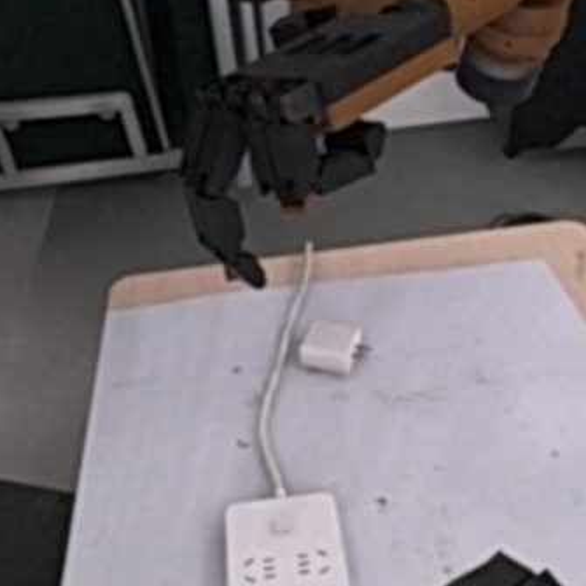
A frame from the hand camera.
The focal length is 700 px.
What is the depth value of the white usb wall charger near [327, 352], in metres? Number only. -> 0.679
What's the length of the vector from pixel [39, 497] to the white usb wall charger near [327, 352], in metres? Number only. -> 0.494
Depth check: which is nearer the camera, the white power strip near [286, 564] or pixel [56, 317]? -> white power strip near [286, 564]
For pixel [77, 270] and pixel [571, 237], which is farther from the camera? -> pixel [77, 270]
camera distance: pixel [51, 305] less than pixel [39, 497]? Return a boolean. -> false
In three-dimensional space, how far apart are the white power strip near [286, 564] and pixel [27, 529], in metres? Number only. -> 0.520
